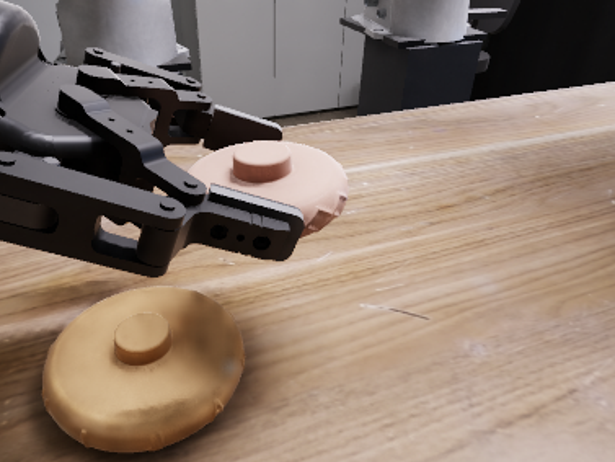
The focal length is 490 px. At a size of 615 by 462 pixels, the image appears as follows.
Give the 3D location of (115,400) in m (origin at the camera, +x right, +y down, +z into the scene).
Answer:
(-0.081, 0.071, 0.201)

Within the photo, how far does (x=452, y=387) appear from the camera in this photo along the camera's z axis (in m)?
0.240

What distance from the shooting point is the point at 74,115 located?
0.170 meters

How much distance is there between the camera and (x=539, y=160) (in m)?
0.451

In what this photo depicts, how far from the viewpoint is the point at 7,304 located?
26.9 centimetres

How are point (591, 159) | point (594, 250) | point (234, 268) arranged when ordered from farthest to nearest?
point (591, 159) > point (594, 250) > point (234, 268)

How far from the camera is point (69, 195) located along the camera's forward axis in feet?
0.448

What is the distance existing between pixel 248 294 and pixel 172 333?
63 millimetres

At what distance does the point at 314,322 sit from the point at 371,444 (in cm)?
7.5

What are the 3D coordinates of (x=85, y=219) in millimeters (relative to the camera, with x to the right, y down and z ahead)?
(-66, -3, 142)

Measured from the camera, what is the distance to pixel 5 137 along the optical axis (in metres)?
0.154

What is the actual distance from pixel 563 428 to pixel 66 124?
240 millimetres

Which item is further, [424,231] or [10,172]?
[424,231]

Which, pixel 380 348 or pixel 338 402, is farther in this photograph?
pixel 380 348

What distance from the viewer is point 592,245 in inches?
13.53

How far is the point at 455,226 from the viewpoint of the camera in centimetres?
35.7

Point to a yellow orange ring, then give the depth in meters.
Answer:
(152, 350), 0.215 meters

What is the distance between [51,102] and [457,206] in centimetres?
29.3
